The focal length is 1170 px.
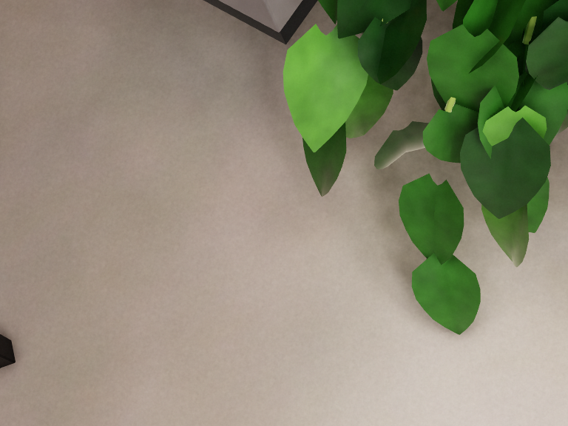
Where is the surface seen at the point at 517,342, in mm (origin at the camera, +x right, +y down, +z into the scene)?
(212, 117, 1060)

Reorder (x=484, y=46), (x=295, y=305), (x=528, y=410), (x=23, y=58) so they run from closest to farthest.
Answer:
1. (x=484, y=46)
2. (x=528, y=410)
3. (x=295, y=305)
4. (x=23, y=58)

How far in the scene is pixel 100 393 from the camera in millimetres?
1130

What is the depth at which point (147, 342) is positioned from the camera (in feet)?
3.731

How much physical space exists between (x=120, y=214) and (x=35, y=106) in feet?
0.550

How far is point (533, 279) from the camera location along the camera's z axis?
3.530 ft

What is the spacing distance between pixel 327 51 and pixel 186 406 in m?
0.400

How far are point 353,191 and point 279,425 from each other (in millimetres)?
238

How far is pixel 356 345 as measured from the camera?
1.091 m

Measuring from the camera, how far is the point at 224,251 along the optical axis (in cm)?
115.2

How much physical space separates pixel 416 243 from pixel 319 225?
0.159 metres

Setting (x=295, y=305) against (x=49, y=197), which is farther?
(x=49, y=197)

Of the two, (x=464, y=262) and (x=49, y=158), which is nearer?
(x=464, y=262)

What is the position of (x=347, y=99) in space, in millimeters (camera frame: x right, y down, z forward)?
(49, -87, 900)

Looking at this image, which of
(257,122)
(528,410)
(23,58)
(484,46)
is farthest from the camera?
(23,58)

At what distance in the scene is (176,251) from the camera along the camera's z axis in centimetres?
116.3

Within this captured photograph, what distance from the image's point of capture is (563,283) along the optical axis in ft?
3.507

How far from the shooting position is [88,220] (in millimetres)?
1196

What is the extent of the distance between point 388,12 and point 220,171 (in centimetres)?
40.4

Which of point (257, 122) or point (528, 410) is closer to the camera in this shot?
point (528, 410)

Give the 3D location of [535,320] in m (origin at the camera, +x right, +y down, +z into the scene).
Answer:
(0.228, 0.098, 1.063)

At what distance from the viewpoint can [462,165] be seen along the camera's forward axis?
82.7 cm

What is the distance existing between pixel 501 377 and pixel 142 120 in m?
0.455
